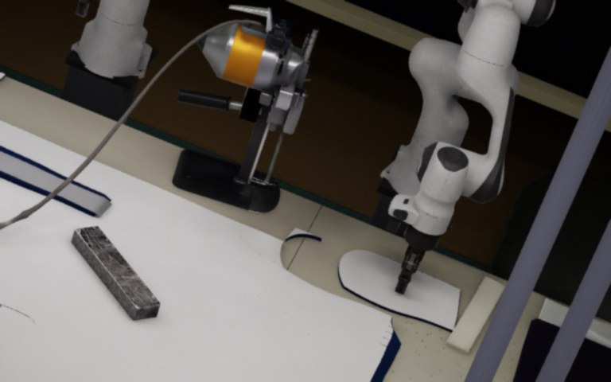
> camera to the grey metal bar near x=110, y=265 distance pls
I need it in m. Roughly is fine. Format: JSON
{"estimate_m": 4.0}
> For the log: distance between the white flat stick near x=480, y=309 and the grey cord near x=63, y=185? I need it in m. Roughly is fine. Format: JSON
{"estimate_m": 1.0}
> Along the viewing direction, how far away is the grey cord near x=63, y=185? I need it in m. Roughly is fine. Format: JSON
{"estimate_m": 4.1}
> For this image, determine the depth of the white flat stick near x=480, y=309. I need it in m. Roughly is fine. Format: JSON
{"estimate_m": 4.4}
